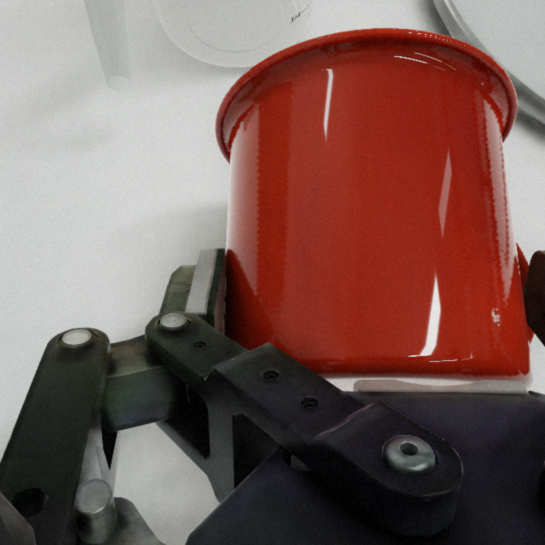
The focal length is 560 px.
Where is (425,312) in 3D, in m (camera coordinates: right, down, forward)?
(0.031, 0.008, 0.115)

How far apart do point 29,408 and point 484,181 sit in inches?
4.27

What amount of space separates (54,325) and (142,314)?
0.03 m

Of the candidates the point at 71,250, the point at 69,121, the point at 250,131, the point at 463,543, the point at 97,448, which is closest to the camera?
the point at 463,543

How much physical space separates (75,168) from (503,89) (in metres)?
0.15

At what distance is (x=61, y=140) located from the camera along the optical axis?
0.732ft

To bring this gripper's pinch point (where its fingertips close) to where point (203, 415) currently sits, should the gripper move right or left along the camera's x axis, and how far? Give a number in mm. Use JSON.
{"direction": "left", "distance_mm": 44}

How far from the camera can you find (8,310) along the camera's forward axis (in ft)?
0.64

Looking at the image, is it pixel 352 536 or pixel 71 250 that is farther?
pixel 71 250

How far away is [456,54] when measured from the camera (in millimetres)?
137

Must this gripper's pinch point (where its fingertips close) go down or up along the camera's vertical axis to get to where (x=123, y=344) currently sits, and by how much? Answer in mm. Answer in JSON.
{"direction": "down", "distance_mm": 19}

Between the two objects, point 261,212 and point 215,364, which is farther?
point 261,212

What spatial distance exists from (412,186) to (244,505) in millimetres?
78

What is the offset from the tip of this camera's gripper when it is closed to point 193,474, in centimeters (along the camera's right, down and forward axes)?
(-5.4, 6.7, 0.3)

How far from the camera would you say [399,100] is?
0.13 metres

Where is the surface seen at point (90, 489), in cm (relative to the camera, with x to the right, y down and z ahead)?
(-2.5, 3.0, 7.7)

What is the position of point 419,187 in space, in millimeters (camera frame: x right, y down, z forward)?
(33, -19, 124)

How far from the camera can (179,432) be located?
0.374 feet

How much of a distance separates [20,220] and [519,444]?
0.18 metres

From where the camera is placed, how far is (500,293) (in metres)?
0.12

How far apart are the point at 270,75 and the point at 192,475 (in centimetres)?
12.1

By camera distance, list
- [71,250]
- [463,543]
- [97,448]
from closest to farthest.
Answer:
[463,543]
[97,448]
[71,250]

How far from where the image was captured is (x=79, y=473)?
0.08 meters

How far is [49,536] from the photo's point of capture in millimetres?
70

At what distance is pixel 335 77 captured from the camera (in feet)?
0.44

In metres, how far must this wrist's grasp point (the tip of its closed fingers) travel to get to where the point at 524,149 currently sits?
0.11
